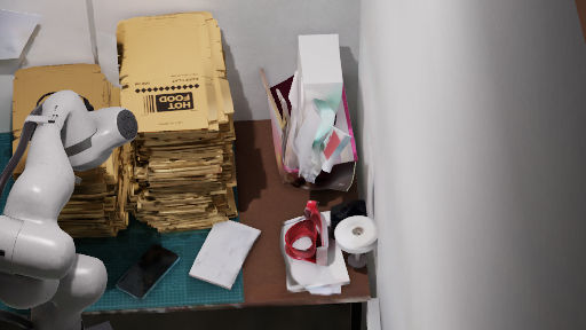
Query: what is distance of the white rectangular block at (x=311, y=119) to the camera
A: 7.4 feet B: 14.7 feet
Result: B
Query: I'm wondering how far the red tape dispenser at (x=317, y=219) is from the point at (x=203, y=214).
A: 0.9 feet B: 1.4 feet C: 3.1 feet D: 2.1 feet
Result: A
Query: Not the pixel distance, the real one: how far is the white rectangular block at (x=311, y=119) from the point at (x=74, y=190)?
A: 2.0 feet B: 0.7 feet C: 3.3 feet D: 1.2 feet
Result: A
